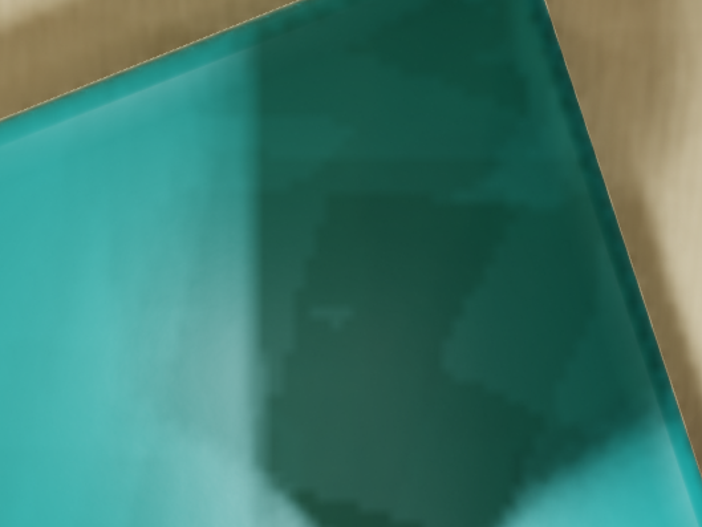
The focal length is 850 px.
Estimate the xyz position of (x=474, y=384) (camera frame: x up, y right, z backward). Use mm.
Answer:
(-25, 26, -176)

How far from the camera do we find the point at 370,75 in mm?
165

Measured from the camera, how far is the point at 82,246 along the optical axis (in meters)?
0.173

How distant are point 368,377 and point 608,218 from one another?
0.058 meters

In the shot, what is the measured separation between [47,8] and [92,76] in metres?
0.021

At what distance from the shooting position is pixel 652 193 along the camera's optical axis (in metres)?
0.236

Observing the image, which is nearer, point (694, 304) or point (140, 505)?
point (140, 505)

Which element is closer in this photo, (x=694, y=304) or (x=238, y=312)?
(x=238, y=312)

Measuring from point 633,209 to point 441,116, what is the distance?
95 millimetres

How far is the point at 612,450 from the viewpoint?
0.585 ft

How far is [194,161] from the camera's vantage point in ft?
0.555

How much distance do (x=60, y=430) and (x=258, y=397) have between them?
0.043 meters

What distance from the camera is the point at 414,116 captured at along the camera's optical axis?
0.166 m

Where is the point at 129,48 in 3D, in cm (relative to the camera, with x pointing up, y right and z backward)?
(5.9, -6.1, -23.2)

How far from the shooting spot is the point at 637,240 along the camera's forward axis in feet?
0.784

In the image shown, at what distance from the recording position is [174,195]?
0.559ft

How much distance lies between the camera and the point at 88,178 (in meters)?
0.170

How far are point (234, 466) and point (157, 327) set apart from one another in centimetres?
3.4

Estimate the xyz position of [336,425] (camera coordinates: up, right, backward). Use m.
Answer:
(-0.034, -0.003, -0.179)

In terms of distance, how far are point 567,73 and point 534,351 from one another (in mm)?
56

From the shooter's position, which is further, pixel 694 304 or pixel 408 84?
pixel 694 304
